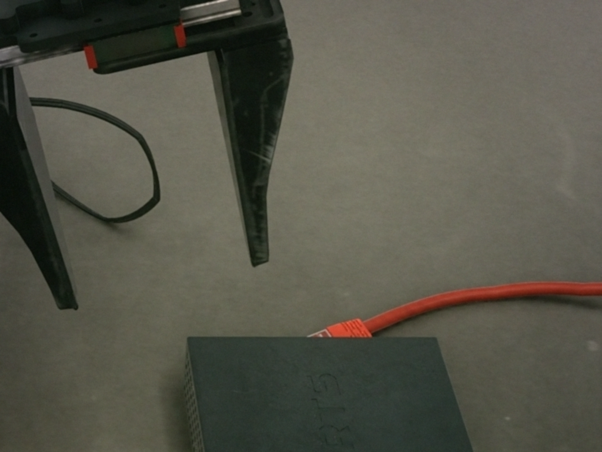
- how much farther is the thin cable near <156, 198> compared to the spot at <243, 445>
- around 0.143 m
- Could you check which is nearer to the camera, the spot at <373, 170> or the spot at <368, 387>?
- the spot at <368, 387>
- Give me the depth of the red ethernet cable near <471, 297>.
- around 0.952 m
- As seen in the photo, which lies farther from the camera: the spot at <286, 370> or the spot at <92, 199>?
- the spot at <92, 199>
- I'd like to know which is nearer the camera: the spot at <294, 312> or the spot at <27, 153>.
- the spot at <27, 153>
